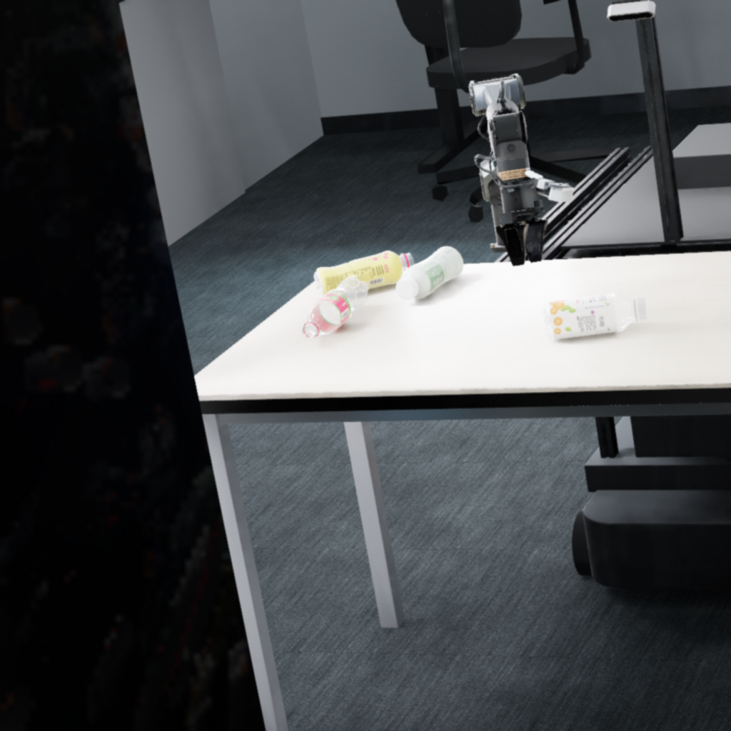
From the camera, how far is the pale green bottle located at (440, 264)? Answer: 4.45 meters.
Tell me the distance from the viewpoint to the point at (183, 533). Answer: 3.99 meters.
Relative to the camera, is the point at (590, 722) nearer than the point at (43, 250)? Answer: No.
Which is farther away in this picture, the point at (312, 473) or the point at (210, 382)? Answer: The point at (312, 473).
